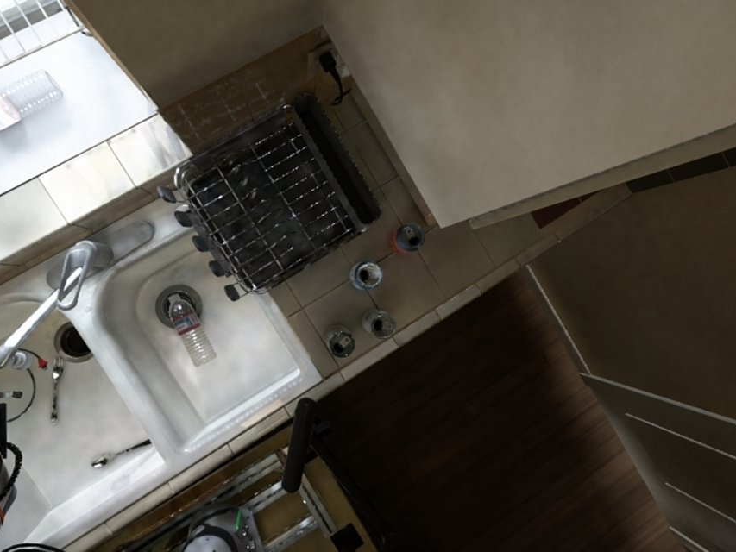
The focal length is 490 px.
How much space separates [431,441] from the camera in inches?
84.68

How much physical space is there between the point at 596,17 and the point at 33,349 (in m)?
1.503

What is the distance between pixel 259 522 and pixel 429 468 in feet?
3.272

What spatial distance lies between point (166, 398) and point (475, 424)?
4.666ft

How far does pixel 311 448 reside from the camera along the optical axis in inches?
53.98

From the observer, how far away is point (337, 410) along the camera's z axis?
209.9 cm

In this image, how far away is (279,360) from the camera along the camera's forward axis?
1.362 metres

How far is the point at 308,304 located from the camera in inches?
46.55

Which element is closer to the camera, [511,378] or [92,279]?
[92,279]

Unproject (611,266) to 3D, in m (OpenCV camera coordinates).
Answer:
(0.796, -0.029, 1.577)

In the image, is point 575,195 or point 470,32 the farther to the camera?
point 575,195

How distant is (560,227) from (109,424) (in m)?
1.321

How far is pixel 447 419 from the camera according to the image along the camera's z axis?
2.162m

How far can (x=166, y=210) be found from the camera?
3.749 ft

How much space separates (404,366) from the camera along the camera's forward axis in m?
2.140

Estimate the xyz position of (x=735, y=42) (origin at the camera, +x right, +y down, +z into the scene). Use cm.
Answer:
(19.3, -12.3, 25.2)

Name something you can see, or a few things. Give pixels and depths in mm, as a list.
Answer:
- red soda can (412, 241): 1096 mm
- beverage can (336, 340): 1037 mm
- faucet spout (3, 361): 920 mm
- dish rack cutlery holder (312, 130): 1135 mm
- clear plastic bottle (185, 313): 1289 mm

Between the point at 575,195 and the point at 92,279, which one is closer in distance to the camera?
the point at 575,195
